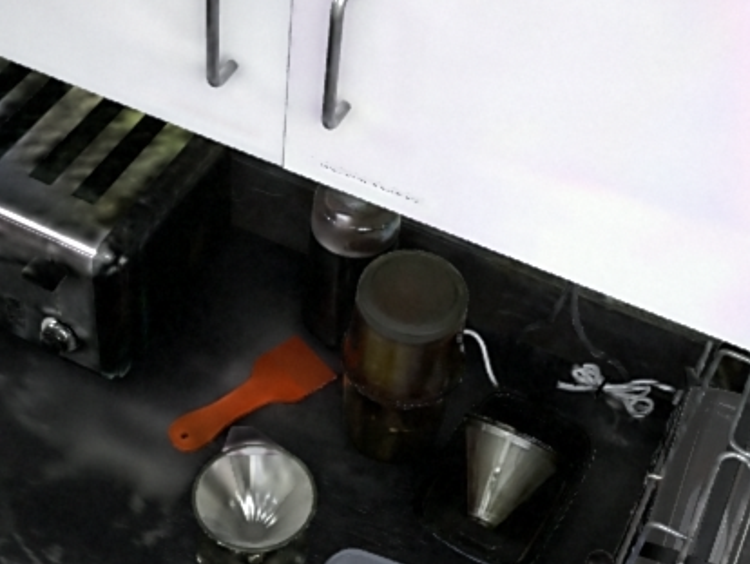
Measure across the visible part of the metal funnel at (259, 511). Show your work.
True span ≈ 10.3 cm
Opposite edges: (193, 511), (315, 511)
Span in the image = 315 − 193 = 122 px
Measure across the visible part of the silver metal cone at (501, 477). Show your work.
True span ≈ 9.7 cm
Opposite edges: (480, 525), (522, 433)
Span in the image = √((522 − 480)² + (525 − 433)²) = 101 px
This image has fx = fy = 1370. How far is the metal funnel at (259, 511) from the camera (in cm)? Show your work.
Distance from the camera = focal length × true span / span in the image = 1370 × 10.3 / 122 = 115.7 cm
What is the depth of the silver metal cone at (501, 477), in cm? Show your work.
Distance from the camera = focal length × true span / span in the image = 1370 × 9.7 / 101 = 131.6 cm
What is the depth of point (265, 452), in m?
1.21
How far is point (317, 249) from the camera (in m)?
1.32
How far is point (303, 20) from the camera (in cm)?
83.1
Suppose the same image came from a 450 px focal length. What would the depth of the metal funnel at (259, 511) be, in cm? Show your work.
Distance from the camera = focal length × true span / span in the image = 450 × 10.3 / 122 = 38.0 cm
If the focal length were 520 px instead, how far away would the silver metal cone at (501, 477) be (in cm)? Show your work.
Distance from the camera = focal length × true span / span in the image = 520 × 9.7 / 101 = 49.9 cm
